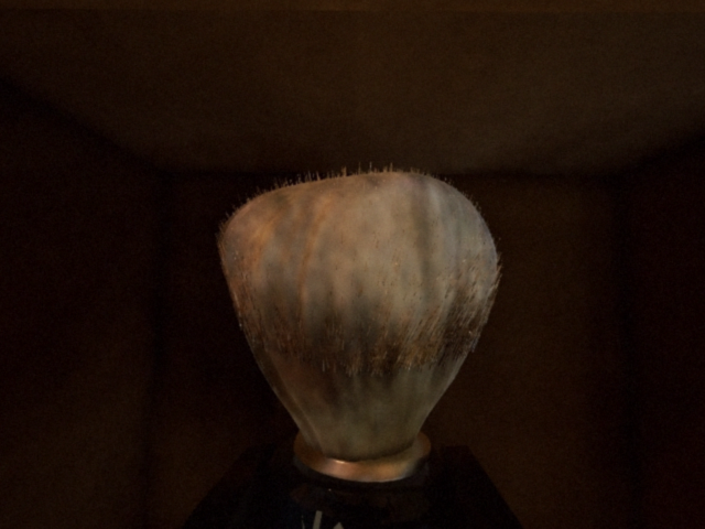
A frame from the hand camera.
[request] Compute the norm of the vector from the black handled shaving brush at (353,360) to point (353,454). Give it in centimeters. Answer in JSON.
[reply] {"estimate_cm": 2.3}
[request] Is point (220,105) further back in the scene than the black handled shaving brush at (353,360)? Answer in JSON.
[reply] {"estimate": true}
[request] What depth would a depth sensor at the camera report for point (492,389) in centimeters? Answer in JSON.
[reply] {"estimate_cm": 10.9}
[request] distance camera point (245,464)
Give it in centimeters. Answer in JSON.
[reply] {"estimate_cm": 7.2}
